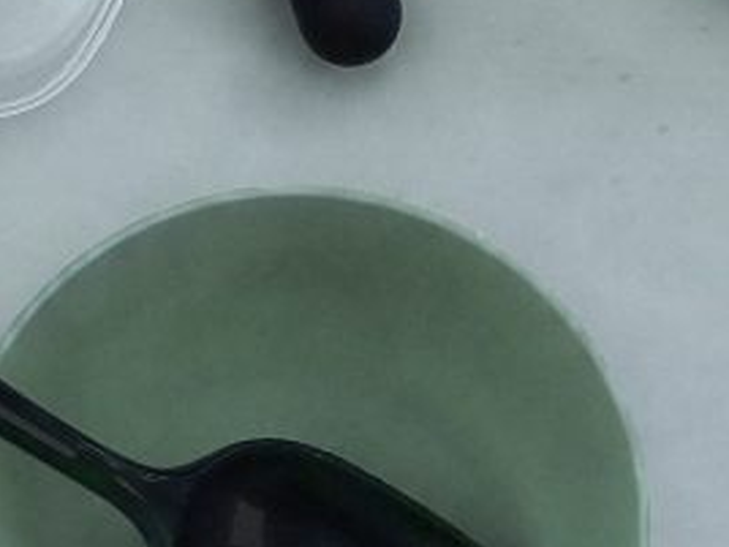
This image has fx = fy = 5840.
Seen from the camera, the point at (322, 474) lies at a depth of 1.27 m.
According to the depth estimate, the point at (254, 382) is 1.30 m from the camera.
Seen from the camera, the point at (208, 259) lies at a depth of 1.27 m.
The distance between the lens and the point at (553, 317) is 1.25 m.
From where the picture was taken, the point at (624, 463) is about 1.24 m away.
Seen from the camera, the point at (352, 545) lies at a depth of 1.28 m.
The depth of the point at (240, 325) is 1.29 m.
